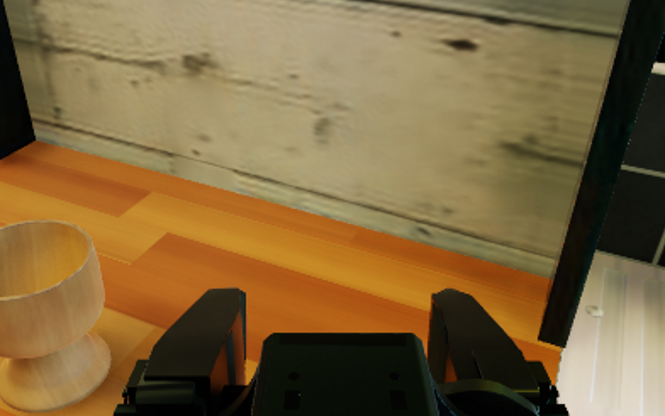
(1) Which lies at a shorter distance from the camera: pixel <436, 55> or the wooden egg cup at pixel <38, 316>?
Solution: the wooden egg cup at pixel <38, 316>
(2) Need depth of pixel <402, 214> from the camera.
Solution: 12.8 inches
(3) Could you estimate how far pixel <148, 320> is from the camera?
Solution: 10.8 inches
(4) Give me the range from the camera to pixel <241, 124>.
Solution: 13.4 inches
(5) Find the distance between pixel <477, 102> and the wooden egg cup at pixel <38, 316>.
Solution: 7.7 inches
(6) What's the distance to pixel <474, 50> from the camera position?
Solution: 10.6 inches
